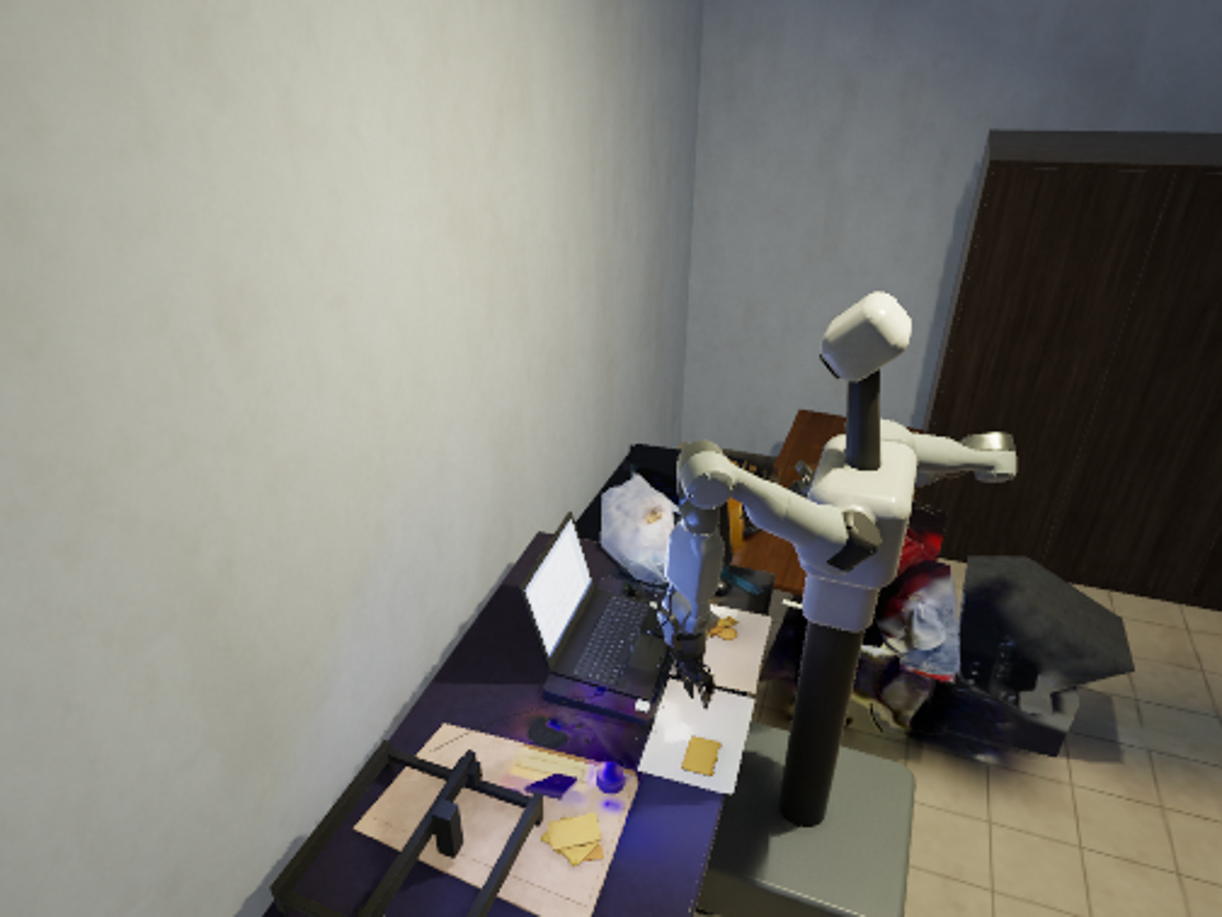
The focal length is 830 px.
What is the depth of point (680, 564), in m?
1.626
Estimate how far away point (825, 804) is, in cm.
227.3
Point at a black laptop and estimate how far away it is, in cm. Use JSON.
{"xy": [617, 631], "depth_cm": 219.1}
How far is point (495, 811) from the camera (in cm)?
176.9
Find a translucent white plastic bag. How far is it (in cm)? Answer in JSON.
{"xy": [641, 551], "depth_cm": 243.7}
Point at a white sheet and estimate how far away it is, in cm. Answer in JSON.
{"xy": [723, 728], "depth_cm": 194.2}
